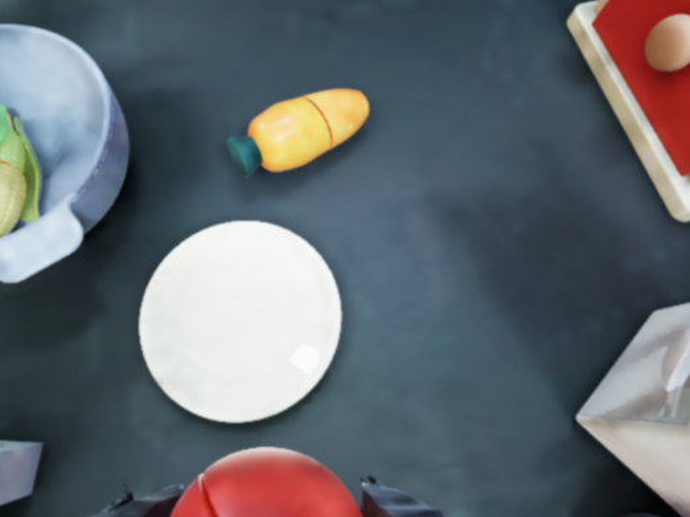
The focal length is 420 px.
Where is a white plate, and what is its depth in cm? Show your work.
Pixel: (242, 345)
Opposite edges: (239, 220), (239, 421)
Span in the image = 421 - 220 = 201 px
Actual span ≈ 9.8 cm
Distance from the camera = focal length × actual span / span in the image = 420 × 9.8 / 201 = 20.5 cm
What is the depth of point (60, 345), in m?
0.215
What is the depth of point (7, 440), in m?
0.201
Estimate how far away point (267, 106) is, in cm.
25.9
